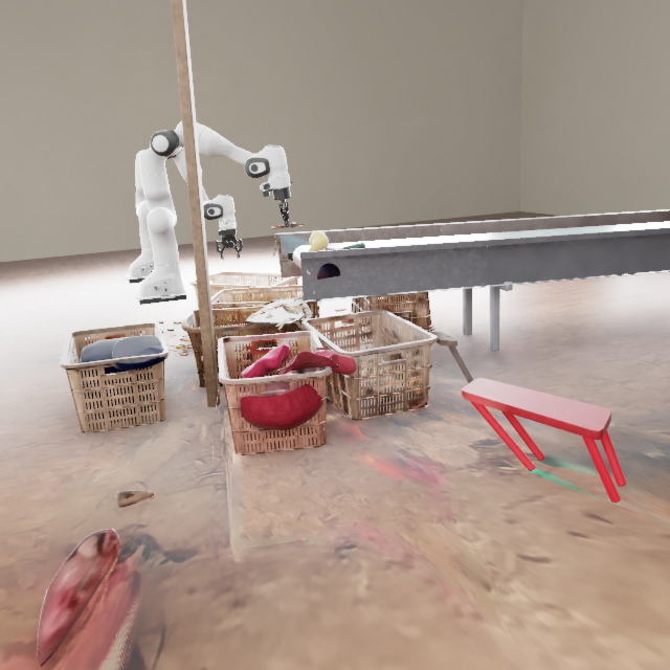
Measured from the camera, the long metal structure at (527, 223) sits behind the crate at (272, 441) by 132 centimeters.
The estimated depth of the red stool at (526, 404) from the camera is 205 centimeters.
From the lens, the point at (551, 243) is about 312 centimeters away.
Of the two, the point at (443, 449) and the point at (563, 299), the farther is the point at (563, 299).
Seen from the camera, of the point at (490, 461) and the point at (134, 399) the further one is the point at (134, 399).
